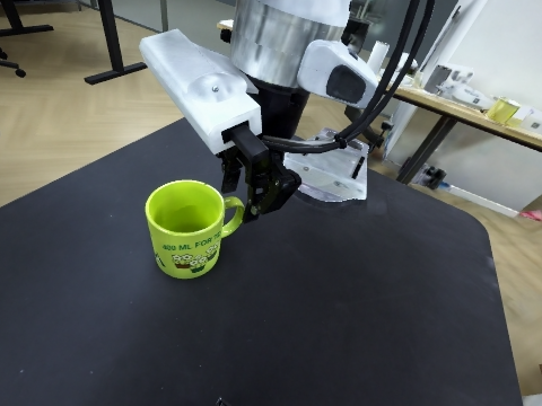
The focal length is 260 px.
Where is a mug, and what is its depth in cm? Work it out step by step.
Pixel: (188, 211)
Edges: (164, 271), (207, 184)
Size in the image = √((207 − 164)² + (271 − 184)²) = 97 px
Physical size ≈ 12.1 cm
Distance from the camera = focal length × physical size ÷ size in the image = 260 × 12.1 ÷ 97 = 32.4 cm
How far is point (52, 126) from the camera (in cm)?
160.8
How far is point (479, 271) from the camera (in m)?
0.437
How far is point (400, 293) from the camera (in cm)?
37.5
